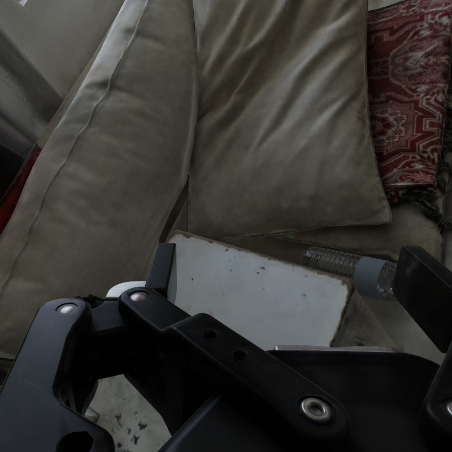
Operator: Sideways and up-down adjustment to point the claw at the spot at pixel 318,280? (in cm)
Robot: 9 centimeters right; 14 centimeters down
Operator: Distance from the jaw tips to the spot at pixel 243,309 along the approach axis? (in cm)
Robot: 25 centimeters
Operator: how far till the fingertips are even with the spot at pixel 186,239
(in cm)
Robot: 36 centimeters
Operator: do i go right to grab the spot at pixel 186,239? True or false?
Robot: false
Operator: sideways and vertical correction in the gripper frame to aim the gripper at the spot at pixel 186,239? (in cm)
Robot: 5 centimeters left; 15 centimeters down
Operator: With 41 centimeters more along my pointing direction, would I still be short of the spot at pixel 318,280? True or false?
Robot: false
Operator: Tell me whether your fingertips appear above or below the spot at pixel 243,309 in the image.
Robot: above
